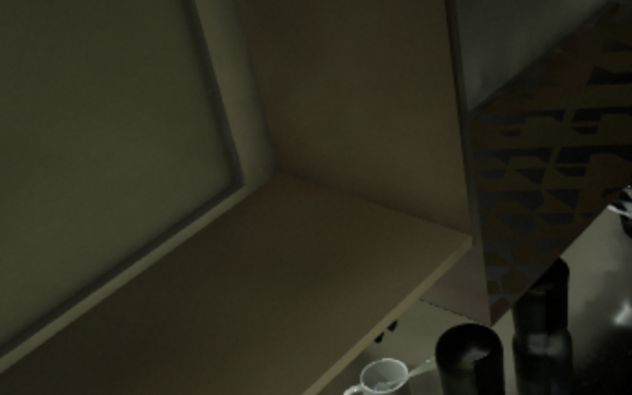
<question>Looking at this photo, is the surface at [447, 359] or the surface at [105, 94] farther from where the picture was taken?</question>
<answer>The surface at [447, 359].</answer>
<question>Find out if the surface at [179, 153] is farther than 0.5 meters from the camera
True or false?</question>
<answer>True.</answer>
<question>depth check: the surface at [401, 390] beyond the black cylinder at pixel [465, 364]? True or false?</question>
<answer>True.</answer>
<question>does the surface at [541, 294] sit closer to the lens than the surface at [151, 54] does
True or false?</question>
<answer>False.</answer>
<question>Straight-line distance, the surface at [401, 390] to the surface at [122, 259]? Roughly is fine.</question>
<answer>Approx. 0.6 meters.</answer>
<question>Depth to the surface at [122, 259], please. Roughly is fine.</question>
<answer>Approx. 1.1 meters.</answer>
